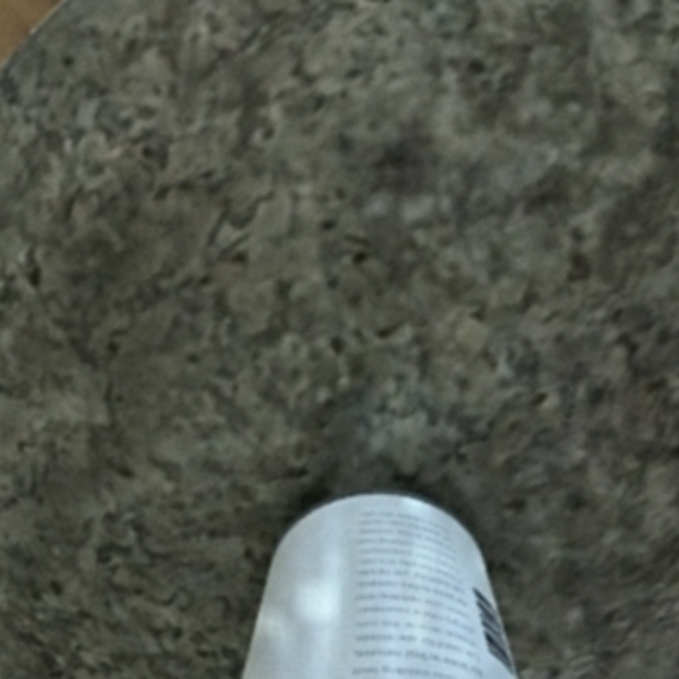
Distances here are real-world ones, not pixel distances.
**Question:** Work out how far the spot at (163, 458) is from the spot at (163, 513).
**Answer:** About 2.2 centimetres.

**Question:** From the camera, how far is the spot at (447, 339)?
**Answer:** Maybe 19.8 centimetres.

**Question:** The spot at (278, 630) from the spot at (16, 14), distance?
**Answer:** 128.9 centimetres

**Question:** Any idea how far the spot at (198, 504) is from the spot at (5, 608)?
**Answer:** Straight line: 11.9 centimetres.

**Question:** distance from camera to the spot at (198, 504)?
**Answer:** The spot at (198, 504) sits about 21.8 centimetres away.

